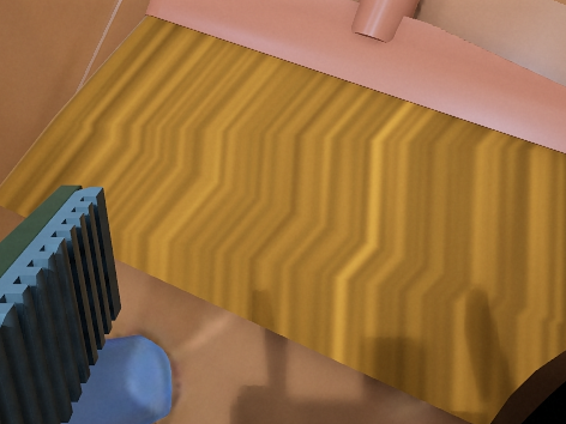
<question>Along the viewing direction, how far away is point x=379, y=53? Roughly is fine.</question>
<answer>Approximately 27 centimetres.</answer>
<question>What's the depth of point x=126, y=113 in this frame? Roughly is fine.</question>
<answer>Point x=126, y=113 sits about 30 centimetres away.</answer>
<question>What's the as-the-crow-flies distance from point x=449, y=319 to point x=296, y=68? Roughly is fine.</question>
<answer>That's roughly 14 centimetres.</answer>
<question>Range to point x=449, y=319? Roughly is fine.</question>
<answer>Looks like 25 centimetres.</answer>
<question>Which would the camera see as farther away: point x=169, y=143 or point x=525, y=163?</question>
<answer>That would be point x=169, y=143.</answer>
<question>How far off is point x=296, y=68 from whoever took this picture? Roughly is fine.</question>
<answer>I'd estimate 28 centimetres.</answer>
<question>the camera and point x=236, y=282 less than 20 centimetres apart? (yes/no)</question>
<answer>No.</answer>
